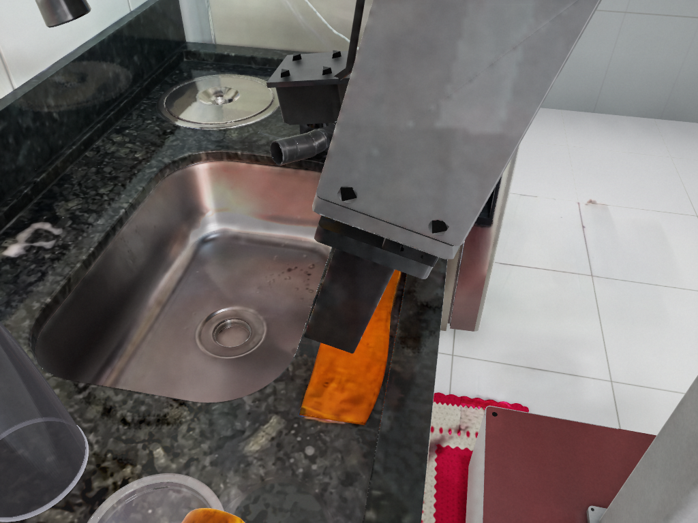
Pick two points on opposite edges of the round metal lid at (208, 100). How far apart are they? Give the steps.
Actual size ~ 20.3 cm
Endpoints: (165, 100), (273, 100)
Size in the image = 273 - 165 = 108 px
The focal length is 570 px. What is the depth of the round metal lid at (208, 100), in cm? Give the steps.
Distance from the camera = focal length * actual size / size in the image = 570 * 20.3 / 108 = 107.1 cm
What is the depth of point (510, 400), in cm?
168.1
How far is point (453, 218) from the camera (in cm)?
15.3
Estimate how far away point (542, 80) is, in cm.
12.5
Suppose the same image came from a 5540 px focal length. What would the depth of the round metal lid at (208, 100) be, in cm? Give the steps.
Distance from the camera = focal length * actual size / size in the image = 5540 * 20.3 / 108 = 1041.3 cm
